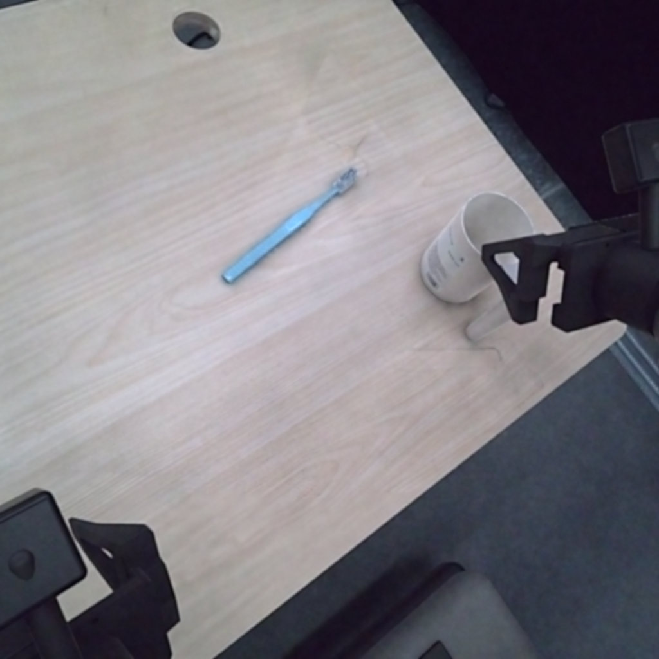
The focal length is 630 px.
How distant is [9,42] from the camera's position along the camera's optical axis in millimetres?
593

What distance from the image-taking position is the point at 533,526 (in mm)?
1260

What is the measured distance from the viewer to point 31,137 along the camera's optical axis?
0.566 metres

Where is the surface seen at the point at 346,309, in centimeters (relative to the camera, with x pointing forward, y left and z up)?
(59.8, -1.6, 1.9)

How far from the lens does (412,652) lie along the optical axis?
932 mm

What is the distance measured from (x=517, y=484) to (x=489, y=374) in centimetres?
75.1

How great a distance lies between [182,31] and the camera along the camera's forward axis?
1431 millimetres

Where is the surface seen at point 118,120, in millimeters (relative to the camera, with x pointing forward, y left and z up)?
(597, 201, 199)

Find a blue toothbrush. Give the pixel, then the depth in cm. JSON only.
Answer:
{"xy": [252, 255], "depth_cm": 58.2}

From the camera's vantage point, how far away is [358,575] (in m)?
1.129

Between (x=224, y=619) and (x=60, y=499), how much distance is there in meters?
0.154

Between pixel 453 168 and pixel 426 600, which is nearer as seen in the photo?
pixel 453 168

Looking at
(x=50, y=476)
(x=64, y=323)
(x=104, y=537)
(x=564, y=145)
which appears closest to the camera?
(x=104, y=537)

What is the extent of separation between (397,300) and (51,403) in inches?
12.73

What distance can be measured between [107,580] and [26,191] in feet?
1.140

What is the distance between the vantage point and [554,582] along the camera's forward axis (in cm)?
123.2

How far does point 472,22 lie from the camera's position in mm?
1562

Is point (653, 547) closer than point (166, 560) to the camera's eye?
No
